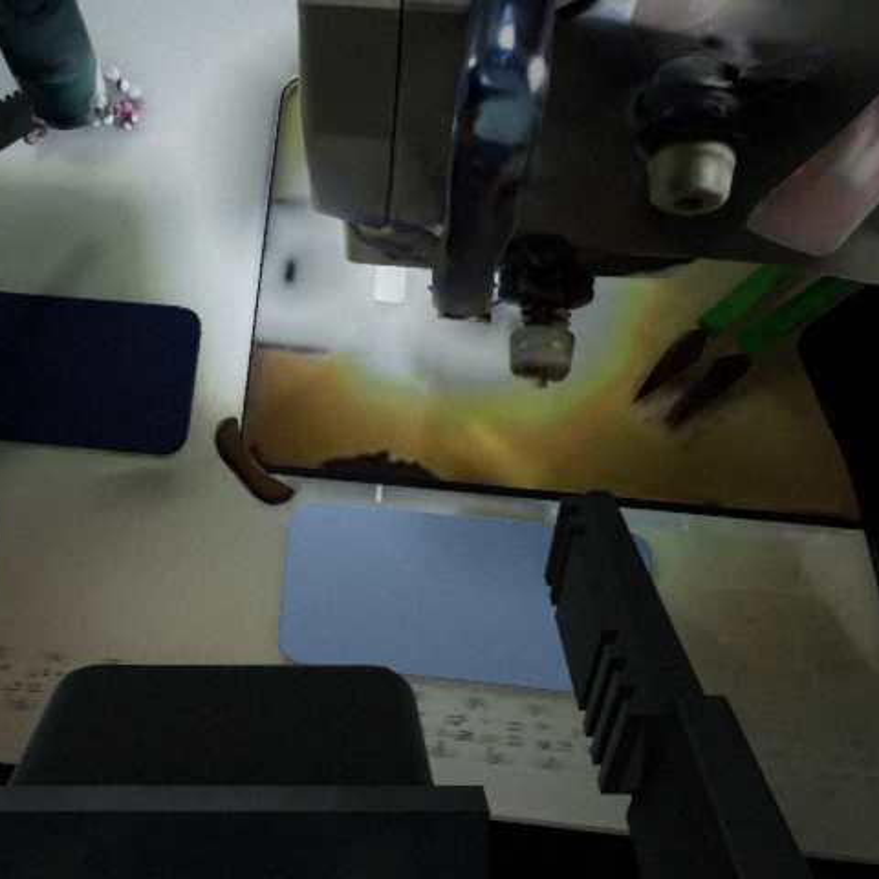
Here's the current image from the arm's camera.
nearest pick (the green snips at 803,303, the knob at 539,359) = The knob
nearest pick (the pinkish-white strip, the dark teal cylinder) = The pinkish-white strip
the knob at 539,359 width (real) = 2 cm
